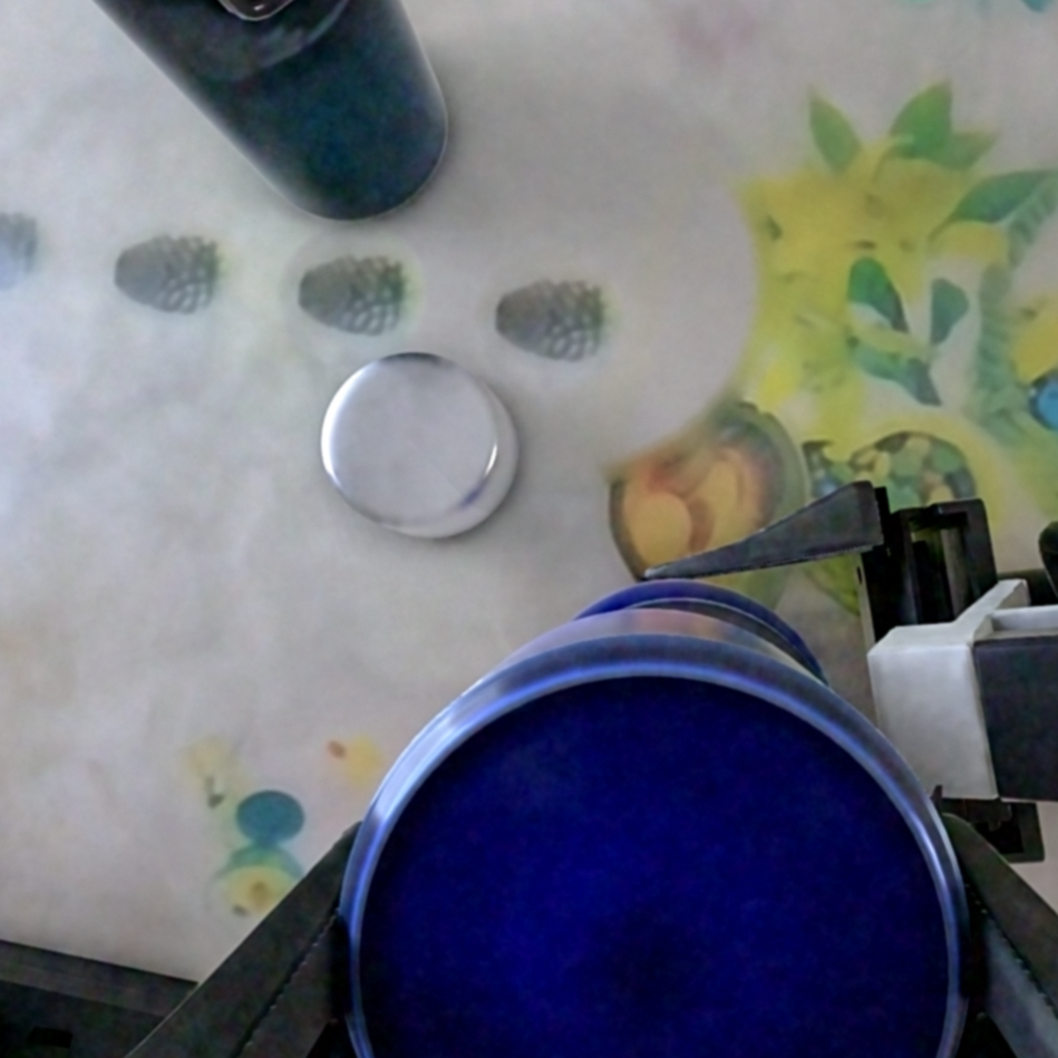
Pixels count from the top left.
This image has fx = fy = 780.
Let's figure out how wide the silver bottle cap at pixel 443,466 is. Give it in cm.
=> Best guess: 7.4 cm.
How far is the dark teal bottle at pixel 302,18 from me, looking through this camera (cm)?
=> It's roughly 23.0 cm from the lens.
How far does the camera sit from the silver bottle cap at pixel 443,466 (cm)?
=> Roughly 28.7 cm.
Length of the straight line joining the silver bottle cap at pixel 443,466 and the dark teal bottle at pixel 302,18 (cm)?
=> approx 14.6 cm
